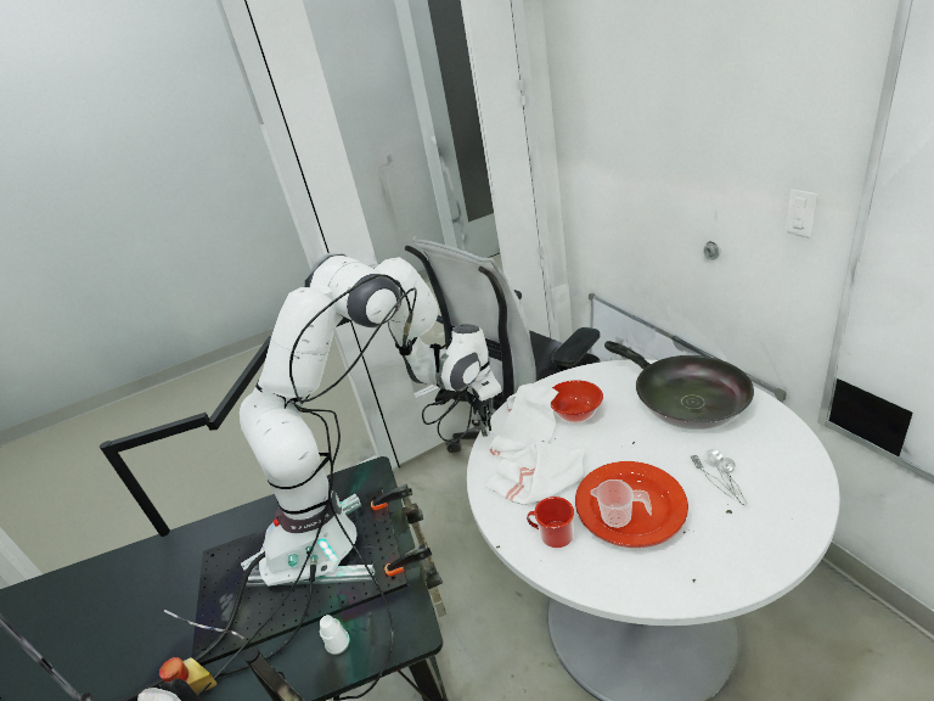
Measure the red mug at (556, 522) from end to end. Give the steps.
Real size ≈ 11.1 cm
Opposite edges: (537, 503), (572, 538)
Apparent size = √((572 − 537)² + (538 − 503)²) = 49 px
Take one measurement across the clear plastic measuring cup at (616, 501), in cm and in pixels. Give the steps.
Real size ≈ 10.9 cm
Opposite edges: (599, 509), (644, 490)
Apparent size = √((644 − 599)² + (509 − 490)²) = 49 px
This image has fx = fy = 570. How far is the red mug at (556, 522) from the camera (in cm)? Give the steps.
Depth = focal length × real size / apparent size = 570 × 11.1 / 49 = 129.1 cm
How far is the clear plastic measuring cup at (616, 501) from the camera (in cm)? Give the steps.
Depth = focal length × real size / apparent size = 570 × 10.9 / 49 = 126.8 cm
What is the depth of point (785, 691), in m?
1.643
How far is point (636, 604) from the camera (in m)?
1.170
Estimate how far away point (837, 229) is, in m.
1.478
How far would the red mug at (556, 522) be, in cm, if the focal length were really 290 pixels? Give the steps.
Depth = focal length × real size / apparent size = 290 × 11.1 / 49 = 65.7 cm
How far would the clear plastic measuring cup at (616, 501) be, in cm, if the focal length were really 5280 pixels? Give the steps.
Depth = focal length × real size / apparent size = 5280 × 10.9 / 49 = 1174.5 cm
